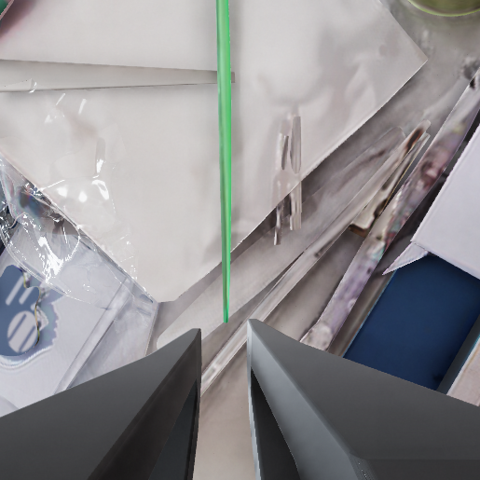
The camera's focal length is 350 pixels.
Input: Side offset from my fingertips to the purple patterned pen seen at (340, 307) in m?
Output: 0.044 meters to the right.
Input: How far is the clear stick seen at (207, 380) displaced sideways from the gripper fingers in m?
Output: 0.007 meters to the left.
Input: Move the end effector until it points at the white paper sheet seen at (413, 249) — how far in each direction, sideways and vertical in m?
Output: 0.071 meters to the right, then 0.017 meters up.
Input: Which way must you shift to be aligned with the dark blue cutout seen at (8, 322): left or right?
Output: Left.
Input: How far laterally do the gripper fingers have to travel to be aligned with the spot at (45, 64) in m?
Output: 0.055 meters to the left.
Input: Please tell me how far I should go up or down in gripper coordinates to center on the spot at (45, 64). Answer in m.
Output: 0.080 meters up.
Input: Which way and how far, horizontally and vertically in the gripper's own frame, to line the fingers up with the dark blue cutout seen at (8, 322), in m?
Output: 0.096 meters to the left, then 0.021 meters down.
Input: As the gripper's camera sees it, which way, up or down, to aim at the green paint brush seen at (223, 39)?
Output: Up.
